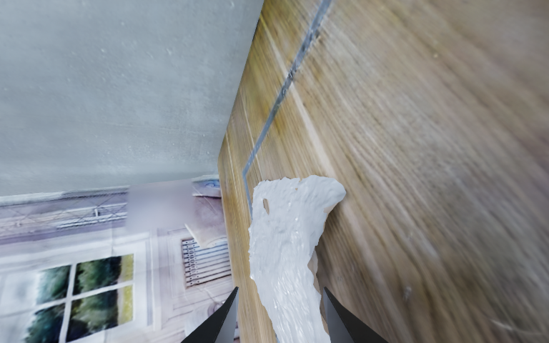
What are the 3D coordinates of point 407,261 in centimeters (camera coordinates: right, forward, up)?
(10.3, 16.1, -7.0)

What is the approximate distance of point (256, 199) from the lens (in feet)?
1.39

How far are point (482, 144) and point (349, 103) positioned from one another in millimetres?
116

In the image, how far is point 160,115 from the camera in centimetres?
58.6

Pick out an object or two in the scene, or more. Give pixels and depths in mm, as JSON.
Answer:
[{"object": "crumpled sheet", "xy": [294, 276], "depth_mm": 289}]

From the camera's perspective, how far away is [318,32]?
0.26 metres

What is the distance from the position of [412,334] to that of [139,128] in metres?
0.71

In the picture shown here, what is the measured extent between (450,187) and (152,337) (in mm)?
675

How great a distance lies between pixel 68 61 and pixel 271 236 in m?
0.54

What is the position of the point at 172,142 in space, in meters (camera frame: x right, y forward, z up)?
(-0.331, 0.683, 0.094)

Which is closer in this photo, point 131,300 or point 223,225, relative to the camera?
point 131,300

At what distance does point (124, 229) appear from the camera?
0.61 meters

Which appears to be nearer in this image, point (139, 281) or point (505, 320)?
point (505, 320)

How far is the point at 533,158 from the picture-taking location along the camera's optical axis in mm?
106

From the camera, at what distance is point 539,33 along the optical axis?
105 mm

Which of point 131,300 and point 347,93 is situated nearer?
point 347,93

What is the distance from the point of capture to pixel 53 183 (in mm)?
714

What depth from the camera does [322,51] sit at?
0.26 m
